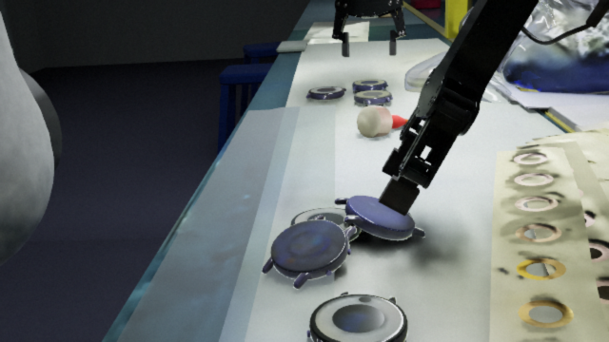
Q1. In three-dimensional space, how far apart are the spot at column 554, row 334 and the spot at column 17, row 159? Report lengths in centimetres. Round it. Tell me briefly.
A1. roughly 28 cm

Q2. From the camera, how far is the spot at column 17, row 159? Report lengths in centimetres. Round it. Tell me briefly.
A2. Roughly 31 cm from the viewpoint.

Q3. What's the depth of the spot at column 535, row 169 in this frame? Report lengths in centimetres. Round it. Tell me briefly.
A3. Estimated at 48 cm.

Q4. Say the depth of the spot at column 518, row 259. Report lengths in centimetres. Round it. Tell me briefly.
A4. It's 36 cm away.

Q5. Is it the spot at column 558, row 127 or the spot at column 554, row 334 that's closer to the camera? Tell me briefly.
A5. The spot at column 554, row 334, it seems.

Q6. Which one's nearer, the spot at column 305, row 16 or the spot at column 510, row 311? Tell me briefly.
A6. Closer: the spot at column 510, row 311

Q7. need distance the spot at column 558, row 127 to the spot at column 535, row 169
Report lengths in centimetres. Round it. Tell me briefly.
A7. Around 19 cm, point to point.

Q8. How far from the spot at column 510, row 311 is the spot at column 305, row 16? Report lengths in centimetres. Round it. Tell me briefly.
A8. It comes to 182 cm.

